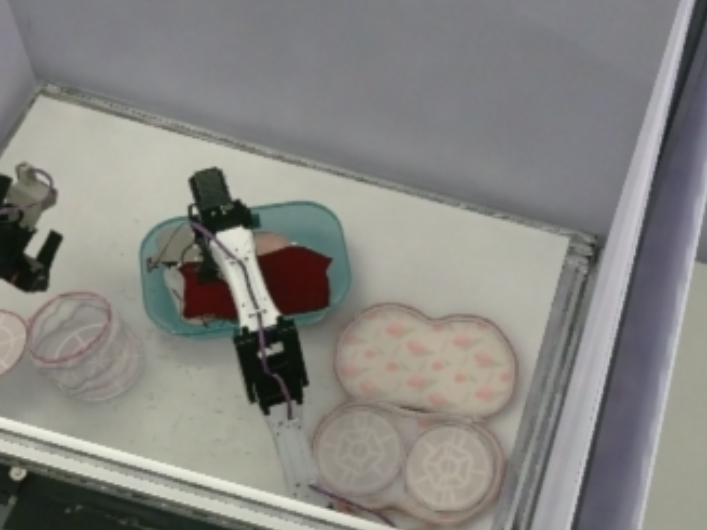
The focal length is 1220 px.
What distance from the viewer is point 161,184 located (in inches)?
94.70

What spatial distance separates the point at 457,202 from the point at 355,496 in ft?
2.157

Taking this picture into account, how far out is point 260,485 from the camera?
2.067 metres

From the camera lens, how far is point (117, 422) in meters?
2.133

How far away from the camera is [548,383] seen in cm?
218.1

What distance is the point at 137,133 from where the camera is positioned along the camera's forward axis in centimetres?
247.5

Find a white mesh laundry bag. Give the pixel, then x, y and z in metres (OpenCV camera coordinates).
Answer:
[81, 366], at (-0.453, 0.170, 2.100)

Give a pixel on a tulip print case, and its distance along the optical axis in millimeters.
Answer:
(392,375), 2164 millimeters

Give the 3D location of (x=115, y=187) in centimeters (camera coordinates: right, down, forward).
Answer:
(-45.5, -15.0, 240.3)

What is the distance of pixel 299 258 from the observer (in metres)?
2.211

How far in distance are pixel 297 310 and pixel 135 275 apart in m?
0.319

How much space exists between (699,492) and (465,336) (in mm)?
489

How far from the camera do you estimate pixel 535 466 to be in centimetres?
213.7

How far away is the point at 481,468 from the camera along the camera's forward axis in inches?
81.07

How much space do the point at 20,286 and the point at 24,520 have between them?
403 millimetres

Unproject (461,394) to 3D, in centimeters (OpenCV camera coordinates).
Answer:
(19.1, 22.9, 214.3)
